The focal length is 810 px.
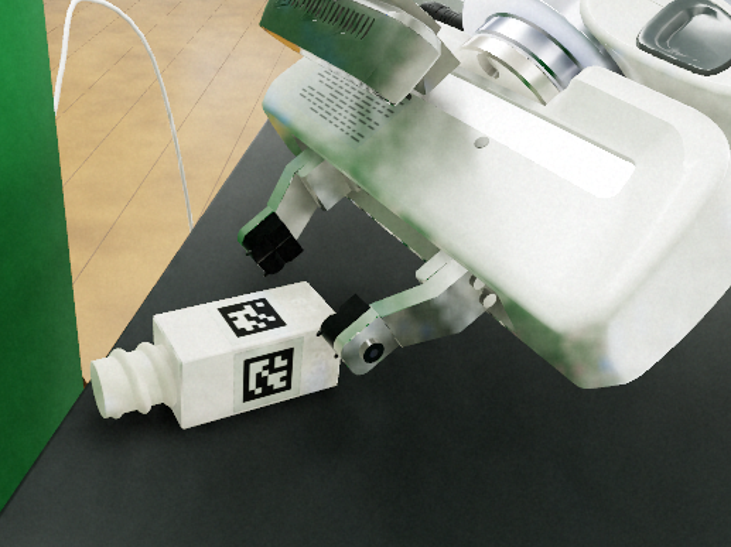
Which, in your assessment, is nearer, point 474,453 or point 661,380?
point 474,453

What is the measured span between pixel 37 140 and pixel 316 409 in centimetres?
57.5

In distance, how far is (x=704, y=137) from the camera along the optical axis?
0.230 metres

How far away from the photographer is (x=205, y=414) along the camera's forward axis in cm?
27.9

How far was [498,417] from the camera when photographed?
30.4cm

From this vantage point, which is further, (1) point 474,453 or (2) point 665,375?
(2) point 665,375

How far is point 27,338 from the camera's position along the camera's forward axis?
784 millimetres

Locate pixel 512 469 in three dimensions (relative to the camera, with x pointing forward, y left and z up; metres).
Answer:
(0.282, -0.048, -0.067)

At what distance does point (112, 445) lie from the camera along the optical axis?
0.879ft

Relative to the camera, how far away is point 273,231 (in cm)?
30.6

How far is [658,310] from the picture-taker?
22.9 cm

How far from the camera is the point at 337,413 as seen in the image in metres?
0.295

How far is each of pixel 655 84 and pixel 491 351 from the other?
0.129m

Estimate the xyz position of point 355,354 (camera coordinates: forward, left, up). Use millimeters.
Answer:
(263, 4, -26)

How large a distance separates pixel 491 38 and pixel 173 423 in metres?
0.174

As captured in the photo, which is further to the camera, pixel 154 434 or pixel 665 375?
pixel 665 375

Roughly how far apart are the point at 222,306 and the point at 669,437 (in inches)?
6.60
